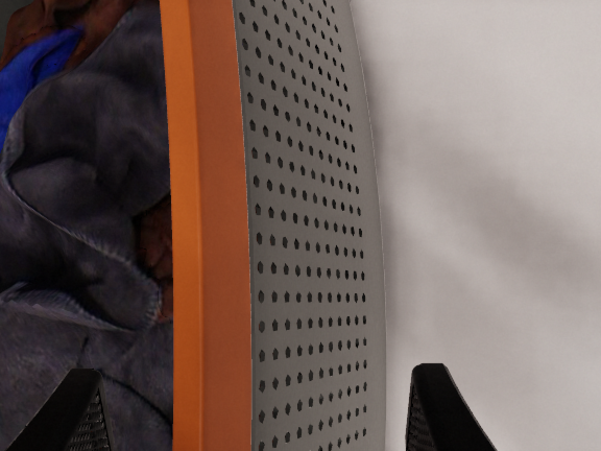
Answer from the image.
Prompt: What depth does the camera see point (385, 250) at?
Response: From where the picture was taken, point (385, 250) is about 39.3 cm away.

Prompt: What depth does the camera see point (8, 174) at?
Response: From where the picture was taken, point (8, 174) is about 34.6 cm away.

Prompt: What depth does the camera see point (586, 442) at?
Response: From where the picture was taken, point (586, 442) is about 34.3 cm away.

Prompt: What depth does the camera see point (481, 176) at?
Response: From where the picture was taken, point (481, 176) is about 37.5 cm away.

